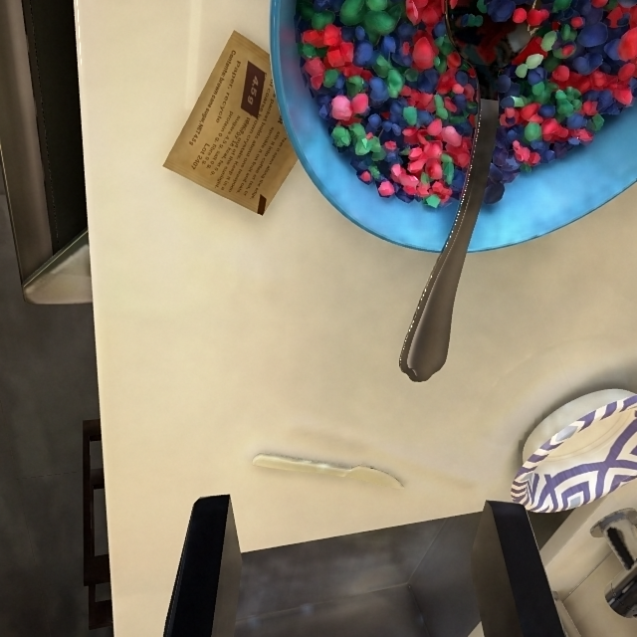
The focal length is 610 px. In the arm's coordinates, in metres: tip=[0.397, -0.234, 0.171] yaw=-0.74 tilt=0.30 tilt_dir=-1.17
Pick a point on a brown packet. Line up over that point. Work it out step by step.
Brown packet: at (240, 136)
Spot straight below the gripper: (210, 111)
Gap right in the picture ≈ 0.011 m
Gap up in the picture ≈ -0.012 m
Picture right, in the arm's axes = (cos(yaw), sin(yaw)) = (cos(-0.74), sin(-0.74)) = (0.738, -0.674)
Picture up, in the arm's axes = (-sin(yaw), cos(yaw)) = (0.674, 0.738)
Move = gap right × picture right + gap up × picture up = 0.011 × (0.738, -0.674) + (-0.012) × (0.674, 0.738) = (0.000, -0.016) m
Target = tip + move = (0.397, -0.234) + (0.000, -0.016) = (0.397, -0.250) m
Length of the move = √(0.000² + (-0.016)²) = 0.016 m
Lined up already (within 0.02 m)? 0.016 < 0.02, so yes
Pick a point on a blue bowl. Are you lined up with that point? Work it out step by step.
Blue bowl: at (309, 143)
Spot straight below the gripper: (210, 111)
Gap right in the picture ≈ 0.026 m
Gap up in the picture ≈ 0.009 m (measured parallel to the ground, though from here the point appears below the landing spot)
Picture right, in the arm's axes = (cos(yaw), sin(yaw)) = (cos(-0.74), sin(-0.74)) = (0.738, -0.674)
Picture up, in the arm's axes = (-sin(yaw), cos(yaw)) = (0.674, 0.738)
Move = gap right × picture right + gap up × picture up = 0.026 × (0.738, -0.674) + 0.009 × (0.674, 0.738) = (0.025, -0.011) m
Target = tip + move = (0.397, -0.234) + (0.025, -0.011) = (0.422, -0.245) m
Length of the move = √(0.025² + (-0.011)²) = 0.027 m
Lined up (within 0.02 m)? 0.027 ≥ 0.02, so no
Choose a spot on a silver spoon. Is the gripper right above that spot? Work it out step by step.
Silver spoon: at (422, 355)
Spot straight below the gripper: (210, 111)
Gap right in the picture ≈ 0.068 m
Gap up in the picture ≈ -0.082 m
Picture right, in the arm's axes = (cos(yaw), sin(yaw)) = (cos(-0.74), sin(-0.74)) = (0.738, -0.674)
Picture up, in the arm's axes = (-sin(yaw), cos(yaw)) = (0.674, 0.738)
Move = gap right × picture right + gap up × picture up = 0.068 × (0.738, -0.674) + (-0.082) × (0.674, 0.738) = (-0.005, -0.106) m
Target = tip + move = (0.397, -0.234) + (-0.005, -0.106) = (0.392, -0.340) m
Length of the move = √((-0.005)² + (-0.106)²) = 0.106 m
Lined up (within 0.02 m)? 0.106 ≥ 0.02, so no
